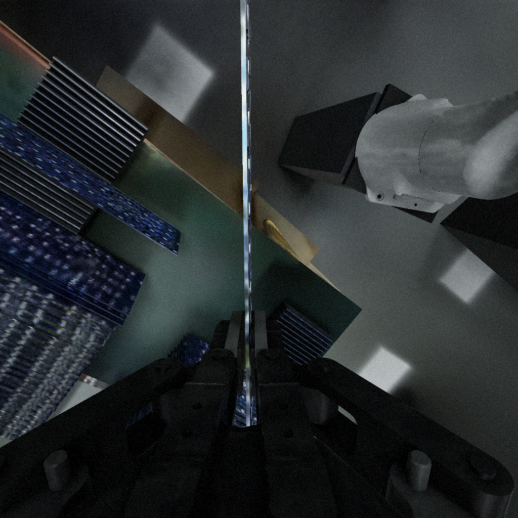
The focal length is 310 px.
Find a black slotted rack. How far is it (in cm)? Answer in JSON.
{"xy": [89, 113], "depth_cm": 42.6}
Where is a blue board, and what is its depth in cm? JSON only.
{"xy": [99, 267], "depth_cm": 44.3}
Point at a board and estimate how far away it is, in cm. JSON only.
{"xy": [246, 5], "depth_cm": 11.1}
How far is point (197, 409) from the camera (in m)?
0.086
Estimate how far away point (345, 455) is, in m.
0.099
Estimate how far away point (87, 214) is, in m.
0.466
